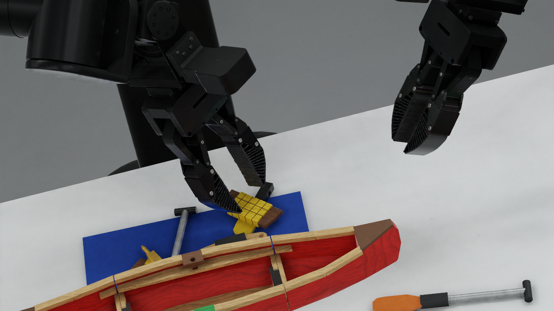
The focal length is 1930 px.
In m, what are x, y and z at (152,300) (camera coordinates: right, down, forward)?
(-0.133, 0.155, 2.062)

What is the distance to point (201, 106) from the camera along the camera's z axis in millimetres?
2136

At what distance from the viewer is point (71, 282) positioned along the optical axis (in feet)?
7.242

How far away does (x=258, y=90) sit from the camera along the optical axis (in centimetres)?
358.3

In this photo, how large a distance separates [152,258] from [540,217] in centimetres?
43.9

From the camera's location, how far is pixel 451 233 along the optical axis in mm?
2169

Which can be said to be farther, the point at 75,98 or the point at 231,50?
the point at 75,98

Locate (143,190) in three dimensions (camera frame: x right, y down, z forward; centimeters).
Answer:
(-16.0, 4.2, 230.4)

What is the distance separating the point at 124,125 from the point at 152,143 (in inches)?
34.81

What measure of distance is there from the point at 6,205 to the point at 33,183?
117.5 centimetres

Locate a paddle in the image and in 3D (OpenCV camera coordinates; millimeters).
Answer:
(425, 300), at (160, 157, 2084)

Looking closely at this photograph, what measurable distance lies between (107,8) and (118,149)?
1.453 meters

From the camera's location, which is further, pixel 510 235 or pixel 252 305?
pixel 510 235

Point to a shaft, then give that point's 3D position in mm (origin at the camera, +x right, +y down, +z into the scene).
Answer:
[188,211], at (-103, 65, 2249)

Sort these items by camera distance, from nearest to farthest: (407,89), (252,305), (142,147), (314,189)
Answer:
(252,305) → (407,89) → (314,189) → (142,147)

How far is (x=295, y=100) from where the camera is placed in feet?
11.629

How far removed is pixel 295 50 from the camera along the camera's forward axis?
365.3cm

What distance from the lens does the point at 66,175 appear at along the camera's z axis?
349.5 cm

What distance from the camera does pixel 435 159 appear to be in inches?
89.09
